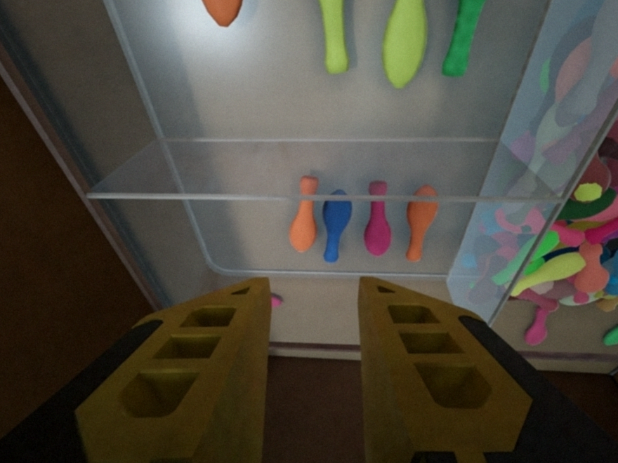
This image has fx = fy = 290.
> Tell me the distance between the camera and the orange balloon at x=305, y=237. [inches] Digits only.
6.2
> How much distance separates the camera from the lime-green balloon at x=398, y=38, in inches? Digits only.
3.9
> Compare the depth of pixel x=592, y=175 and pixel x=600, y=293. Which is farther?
pixel x=600, y=293
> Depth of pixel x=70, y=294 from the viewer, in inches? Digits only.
5.9
